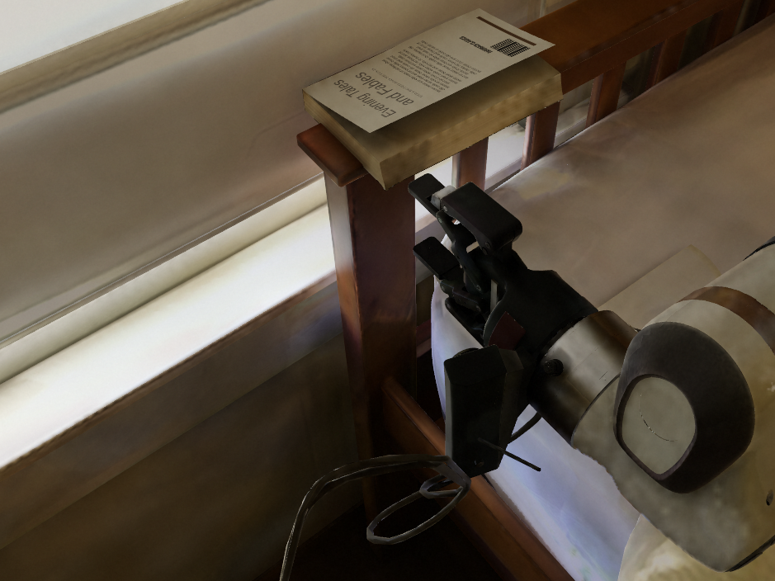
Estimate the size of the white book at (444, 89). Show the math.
Real size ≈ 20.2 cm
Edge pixels: (340, 141), (543, 40)
Apparent size = √((543 - 340)² + (141 - 40)²) = 227 px
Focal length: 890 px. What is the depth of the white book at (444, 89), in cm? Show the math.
Distance = focal length · real size / apparent size = 890 · 20.2 / 227 = 79.2 cm
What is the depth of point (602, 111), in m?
0.999
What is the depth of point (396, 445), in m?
1.105
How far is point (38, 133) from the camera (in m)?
0.635
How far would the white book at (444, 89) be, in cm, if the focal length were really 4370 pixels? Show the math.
Distance = focal length · real size / apparent size = 4370 · 20.2 / 227 = 388.9 cm
